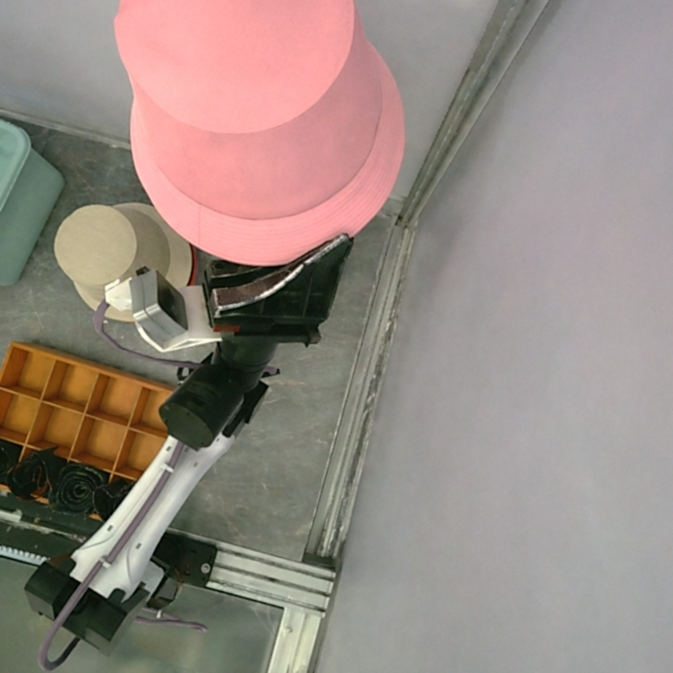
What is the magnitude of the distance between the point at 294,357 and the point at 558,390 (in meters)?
0.645

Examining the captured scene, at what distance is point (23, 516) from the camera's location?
788mm

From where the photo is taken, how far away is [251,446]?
80.3 cm

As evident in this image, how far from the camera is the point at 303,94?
8.75 inches

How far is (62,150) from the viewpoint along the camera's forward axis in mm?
831

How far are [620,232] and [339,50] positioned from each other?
0.174 meters

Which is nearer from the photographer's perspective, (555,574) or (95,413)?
(555,574)

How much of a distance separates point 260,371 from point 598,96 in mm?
342

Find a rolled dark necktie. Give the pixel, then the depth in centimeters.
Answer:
[20, 478], 74.7 centimeters

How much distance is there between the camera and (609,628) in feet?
0.441

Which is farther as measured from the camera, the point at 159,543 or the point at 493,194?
the point at 159,543

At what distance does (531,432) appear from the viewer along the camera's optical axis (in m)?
0.213

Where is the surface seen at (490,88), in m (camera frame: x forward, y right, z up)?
(0.425, 0.162, 0.261)

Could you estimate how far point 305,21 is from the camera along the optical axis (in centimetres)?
22.2

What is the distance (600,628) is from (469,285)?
0.977 feet

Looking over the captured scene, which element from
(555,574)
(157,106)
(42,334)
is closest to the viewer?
(555,574)

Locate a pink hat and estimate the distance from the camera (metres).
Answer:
(223, 150), 0.237 metres

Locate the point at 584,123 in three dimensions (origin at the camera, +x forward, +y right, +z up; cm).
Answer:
(23.9, 14.7, 12.7)

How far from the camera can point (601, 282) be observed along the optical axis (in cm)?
18.4
